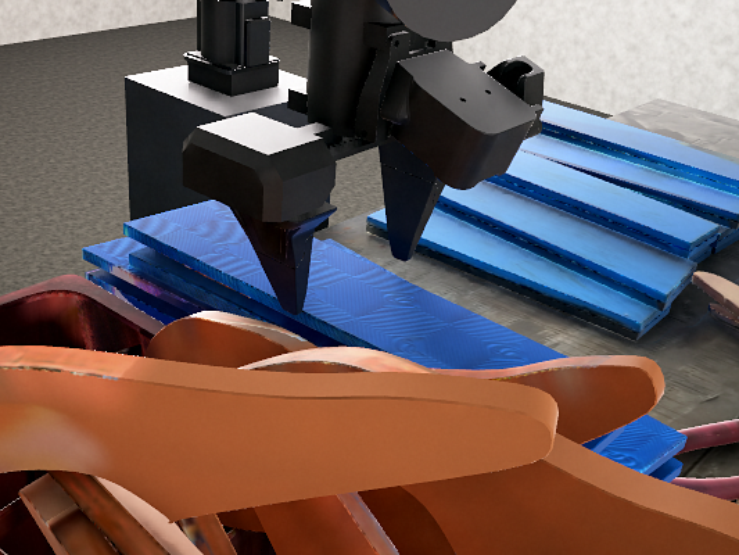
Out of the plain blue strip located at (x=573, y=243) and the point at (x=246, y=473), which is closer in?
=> the point at (x=246, y=473)
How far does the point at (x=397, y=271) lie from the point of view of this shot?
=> 84.9 centimeters
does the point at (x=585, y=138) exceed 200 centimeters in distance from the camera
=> nope
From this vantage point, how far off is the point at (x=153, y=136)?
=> 87.1 centimeters
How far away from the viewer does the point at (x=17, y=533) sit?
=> 39.0 centimeters
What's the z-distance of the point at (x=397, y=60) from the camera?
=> 41.7 centimeters
